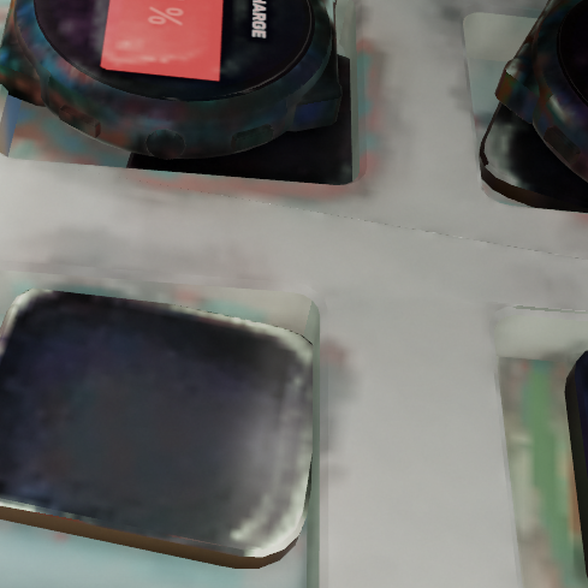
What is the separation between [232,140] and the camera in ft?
0.57

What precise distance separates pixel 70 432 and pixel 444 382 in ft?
0.17

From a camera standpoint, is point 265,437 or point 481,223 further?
point 481,223

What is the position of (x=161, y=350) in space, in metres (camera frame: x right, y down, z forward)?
(-0.019, 0.008, 0.156)

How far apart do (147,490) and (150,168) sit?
6.0 centimetres

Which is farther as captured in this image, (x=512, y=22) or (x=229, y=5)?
(x=512, y=22)

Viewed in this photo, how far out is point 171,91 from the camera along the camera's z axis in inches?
6.76

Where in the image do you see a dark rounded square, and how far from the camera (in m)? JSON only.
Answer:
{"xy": [67, 399], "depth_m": 0.148}

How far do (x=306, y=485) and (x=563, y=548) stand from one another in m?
0.04

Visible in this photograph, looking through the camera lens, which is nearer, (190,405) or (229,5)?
(190,405)

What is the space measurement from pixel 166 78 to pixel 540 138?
0.225 feet

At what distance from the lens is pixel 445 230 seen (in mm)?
171

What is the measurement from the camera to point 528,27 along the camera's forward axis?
0.686 feet

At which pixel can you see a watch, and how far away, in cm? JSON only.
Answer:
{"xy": [219, 61], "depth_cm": 17.8}

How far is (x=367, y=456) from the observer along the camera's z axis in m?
0.14

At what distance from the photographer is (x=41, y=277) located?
15.7cm

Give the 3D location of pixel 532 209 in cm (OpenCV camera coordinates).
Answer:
(3.8, -1.3, 17.4)

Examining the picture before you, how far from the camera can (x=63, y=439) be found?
0.472 ft

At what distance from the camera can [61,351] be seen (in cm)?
15.3
